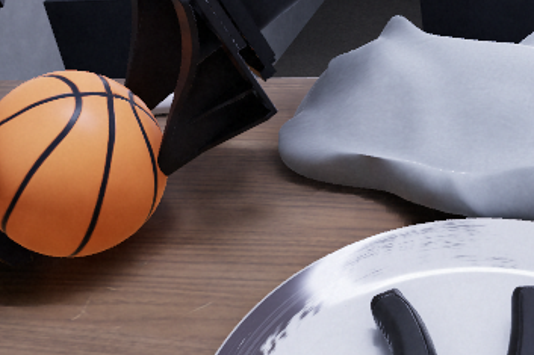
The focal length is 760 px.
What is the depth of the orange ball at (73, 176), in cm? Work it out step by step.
True size ≈ 11.2 cm
Edge pixels: (65, 256), (84, 71)
Size in the image = √((84 − 65)² + (256 − 71)²) = 186 px
Depth = focal length × true size / size in the image = 760 × 11.2 / 186 = 45.8 cm
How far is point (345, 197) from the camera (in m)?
0.509
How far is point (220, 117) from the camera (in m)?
0.477
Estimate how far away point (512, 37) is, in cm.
86.7
